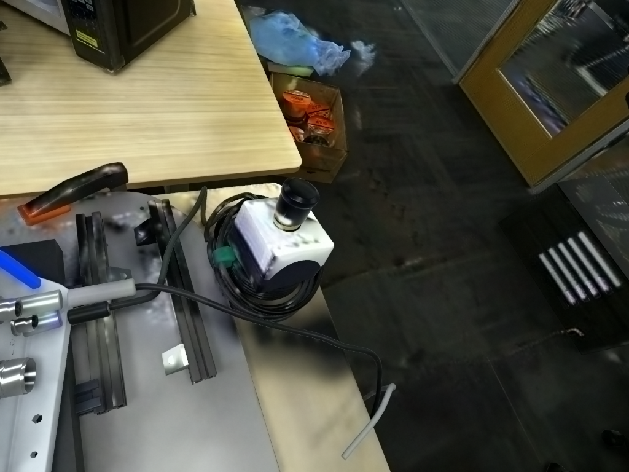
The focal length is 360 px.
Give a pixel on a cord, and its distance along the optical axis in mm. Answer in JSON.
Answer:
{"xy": [363, 433], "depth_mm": 309}

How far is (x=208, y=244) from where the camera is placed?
40.3cm

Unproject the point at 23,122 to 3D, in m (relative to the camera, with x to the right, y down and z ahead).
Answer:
(-0.505, -0.197, 0.616)

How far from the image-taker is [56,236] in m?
0.364

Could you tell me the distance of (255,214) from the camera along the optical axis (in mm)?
347

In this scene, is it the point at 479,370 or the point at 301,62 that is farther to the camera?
the point at 301,62

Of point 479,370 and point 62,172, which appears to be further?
point 479,370

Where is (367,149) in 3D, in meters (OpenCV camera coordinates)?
(0.281, -0.456, 1.877)

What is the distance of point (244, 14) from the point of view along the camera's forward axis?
1.809 meters

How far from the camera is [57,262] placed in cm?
31.2

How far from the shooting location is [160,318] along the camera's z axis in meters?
0.355

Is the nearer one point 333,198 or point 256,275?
point 256,275

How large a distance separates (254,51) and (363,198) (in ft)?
3.030

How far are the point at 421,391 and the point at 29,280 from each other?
4.345 feet

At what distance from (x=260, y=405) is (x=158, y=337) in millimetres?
122

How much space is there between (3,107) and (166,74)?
29.9 cm

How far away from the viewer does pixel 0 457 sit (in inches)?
8.86

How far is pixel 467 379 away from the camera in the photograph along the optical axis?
139.6 cm
